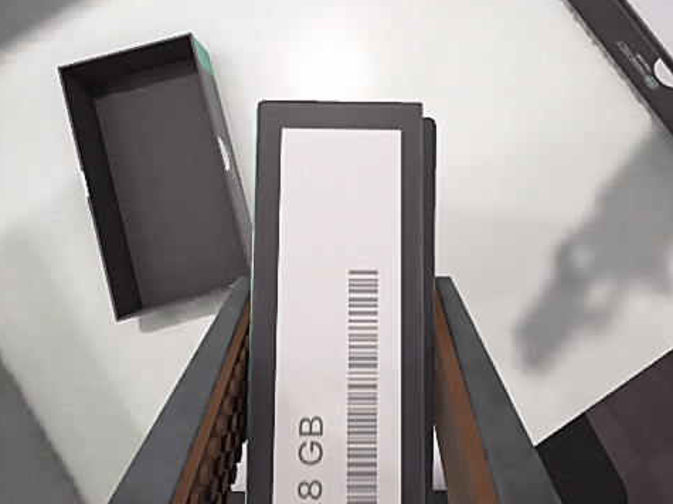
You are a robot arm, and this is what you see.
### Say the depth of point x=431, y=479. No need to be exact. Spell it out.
nine centimetres

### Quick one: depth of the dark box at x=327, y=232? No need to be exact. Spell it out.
nine centimetres

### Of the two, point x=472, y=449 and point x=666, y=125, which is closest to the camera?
point x=472, y=449

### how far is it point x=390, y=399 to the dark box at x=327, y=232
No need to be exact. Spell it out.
four centimetres

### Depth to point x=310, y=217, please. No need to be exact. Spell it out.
nine centimetres

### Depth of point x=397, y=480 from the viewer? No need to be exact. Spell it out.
nine centimetres

